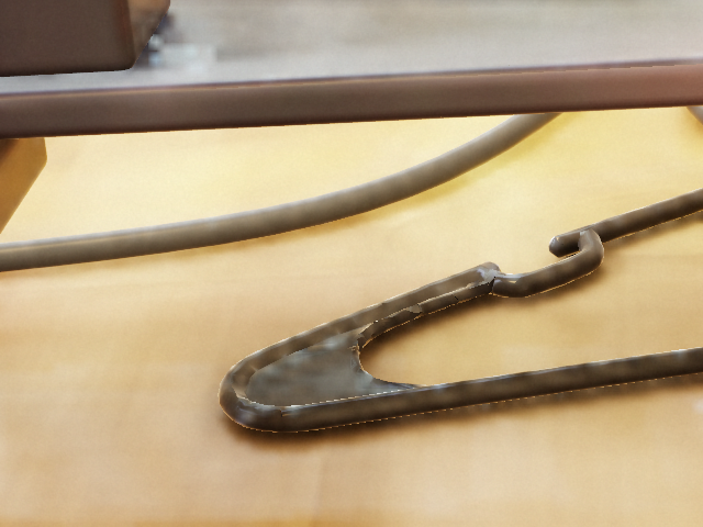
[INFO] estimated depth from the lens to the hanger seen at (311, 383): 58.7 centimetres
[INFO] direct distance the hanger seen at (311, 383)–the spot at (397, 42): 10.2 centimetres
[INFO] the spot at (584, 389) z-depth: 57.9 centimetres
